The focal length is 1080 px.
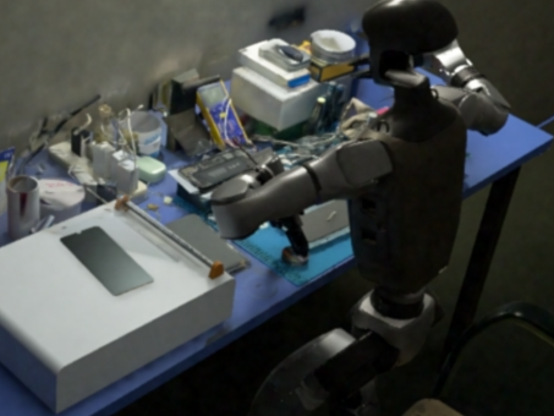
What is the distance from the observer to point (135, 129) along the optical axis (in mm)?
2121

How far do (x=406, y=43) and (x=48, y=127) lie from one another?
2.620 feet

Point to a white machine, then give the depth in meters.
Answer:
(103, 338), 1.529 meters

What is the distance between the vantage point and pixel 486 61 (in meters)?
3.386

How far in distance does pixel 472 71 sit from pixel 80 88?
746mm

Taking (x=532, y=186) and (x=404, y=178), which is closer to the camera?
(x=404, y=178)

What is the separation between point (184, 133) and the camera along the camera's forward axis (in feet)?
6.928

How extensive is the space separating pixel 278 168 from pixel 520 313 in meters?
0.669

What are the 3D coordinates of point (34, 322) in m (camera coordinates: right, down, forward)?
(-0.343, 0.162, 1.538)

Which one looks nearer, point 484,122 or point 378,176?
point 378,176

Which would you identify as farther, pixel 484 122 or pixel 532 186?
pixel 532 186

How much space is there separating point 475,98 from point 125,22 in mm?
702

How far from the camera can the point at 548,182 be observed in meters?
3.657

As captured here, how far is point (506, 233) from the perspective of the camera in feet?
11.088

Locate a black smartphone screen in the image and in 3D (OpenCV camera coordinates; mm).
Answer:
(97,247), at (-280, 62, 1691)

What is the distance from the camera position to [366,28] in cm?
161.5

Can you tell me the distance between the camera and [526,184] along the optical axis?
3.632 m

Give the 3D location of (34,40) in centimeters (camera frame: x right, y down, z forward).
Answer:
(-43.1, -29.7, 193.9)

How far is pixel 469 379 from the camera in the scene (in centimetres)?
280.6
